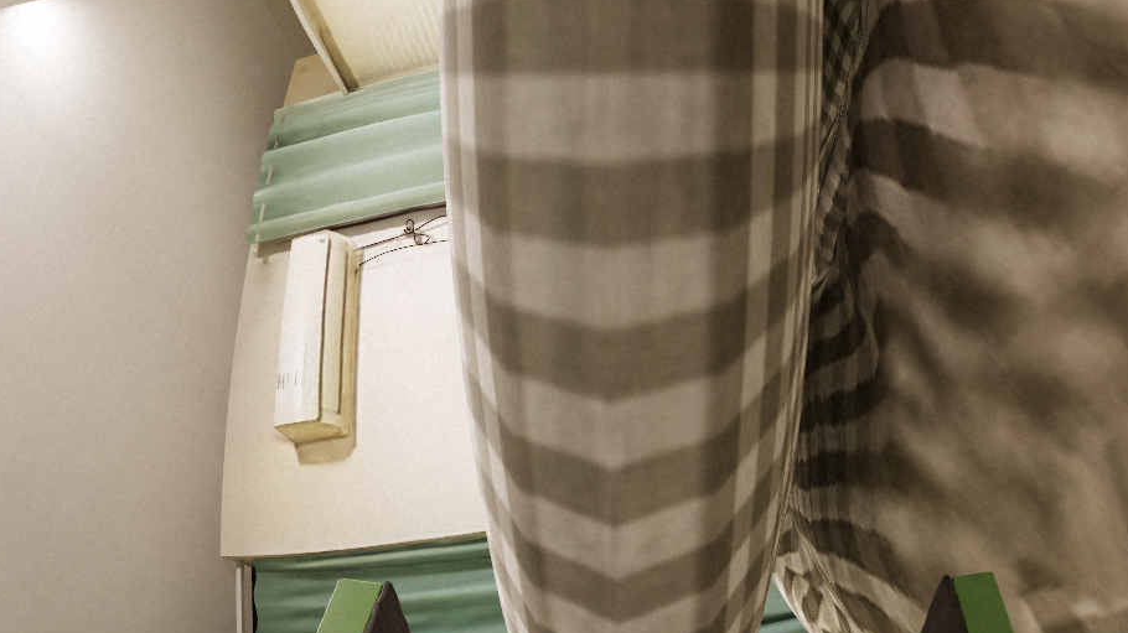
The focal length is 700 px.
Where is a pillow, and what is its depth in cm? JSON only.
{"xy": [660, 518], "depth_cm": 10.3}
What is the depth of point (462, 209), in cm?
11.0
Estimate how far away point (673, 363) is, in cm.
9.6
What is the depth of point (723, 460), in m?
0.11
